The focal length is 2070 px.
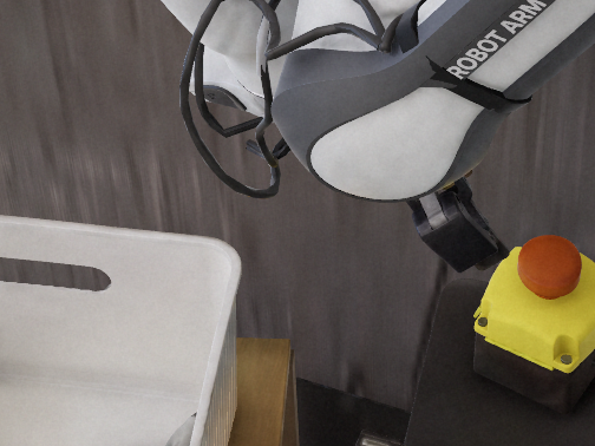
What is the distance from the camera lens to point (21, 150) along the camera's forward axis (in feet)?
6.17

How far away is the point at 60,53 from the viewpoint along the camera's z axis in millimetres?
1753

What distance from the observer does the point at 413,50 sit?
0.89 metres

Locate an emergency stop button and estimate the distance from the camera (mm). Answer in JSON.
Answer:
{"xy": [561, 289], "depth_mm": 1301}

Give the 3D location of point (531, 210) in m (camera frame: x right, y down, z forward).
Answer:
(0.188, -0.010, 1.667)

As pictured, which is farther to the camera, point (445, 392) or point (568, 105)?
point (568, 105)

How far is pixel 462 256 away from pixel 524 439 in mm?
224

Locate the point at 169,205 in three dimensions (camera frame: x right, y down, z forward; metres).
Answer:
(-0.115, -0.015, 1.857)

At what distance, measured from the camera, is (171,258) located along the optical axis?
1389 mm

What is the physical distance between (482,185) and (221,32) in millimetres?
679

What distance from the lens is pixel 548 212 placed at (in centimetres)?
166.2

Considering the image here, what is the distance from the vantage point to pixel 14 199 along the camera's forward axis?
1946mm

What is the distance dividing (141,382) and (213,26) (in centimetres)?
52.5

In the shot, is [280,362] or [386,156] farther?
[280,362]

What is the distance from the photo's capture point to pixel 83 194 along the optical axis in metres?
1.90

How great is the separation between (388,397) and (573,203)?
0.38 meters

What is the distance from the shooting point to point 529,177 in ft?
5.38

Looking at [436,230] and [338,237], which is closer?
[436,230]
